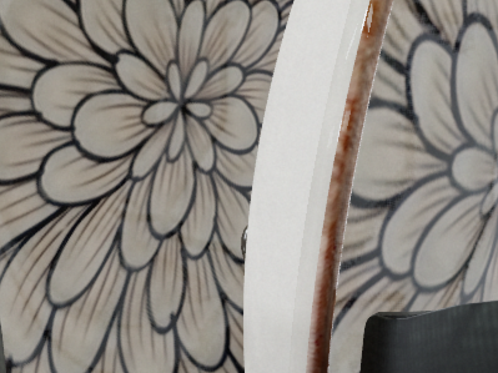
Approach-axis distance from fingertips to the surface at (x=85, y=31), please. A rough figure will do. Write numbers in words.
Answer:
twelve centimetres
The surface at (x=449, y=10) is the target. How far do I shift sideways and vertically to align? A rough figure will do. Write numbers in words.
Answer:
five centimetres to the right, then one centimetre up
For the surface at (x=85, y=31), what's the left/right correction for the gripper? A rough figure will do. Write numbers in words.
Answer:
two centimetres to the left
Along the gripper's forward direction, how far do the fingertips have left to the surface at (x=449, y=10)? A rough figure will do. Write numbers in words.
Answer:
six centimetres
